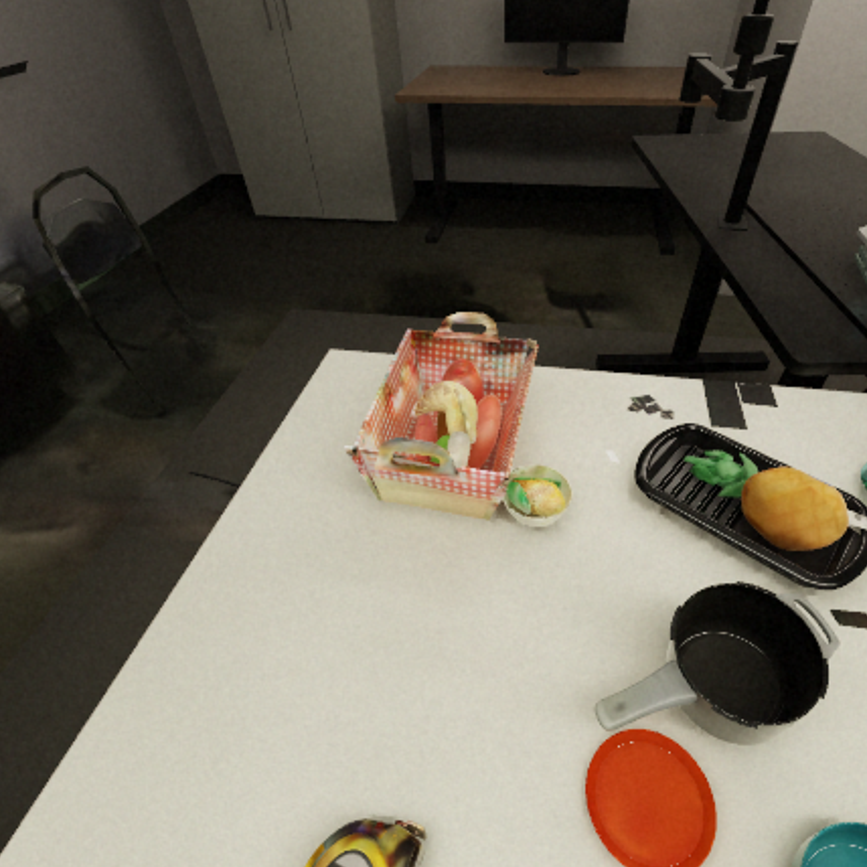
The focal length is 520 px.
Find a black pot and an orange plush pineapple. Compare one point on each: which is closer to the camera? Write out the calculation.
Black pot: at (746, 673), depth: about 48.0 cm
Orange plush pineapple: at (795, 509), depth: about 54.0 cm
Depths: 48.0 < 54.0
Closer to the camera: black pot
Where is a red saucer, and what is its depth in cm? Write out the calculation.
Location: (663, 789)
Edges: (595, 832), (704, 778)
Span in the image = sqrt((704 - 595)^2 + (832 - 778)^2) = 122 px
Actual span: about 10.0 cm
Distance = focal length * actual span / span in the image = 520 * 10.0 / 122 = 42.6 cm
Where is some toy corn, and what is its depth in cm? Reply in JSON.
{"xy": [537, 491], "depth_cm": 58.7}
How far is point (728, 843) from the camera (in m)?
0.400
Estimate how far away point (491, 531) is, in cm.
61.3
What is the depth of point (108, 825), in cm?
41.6
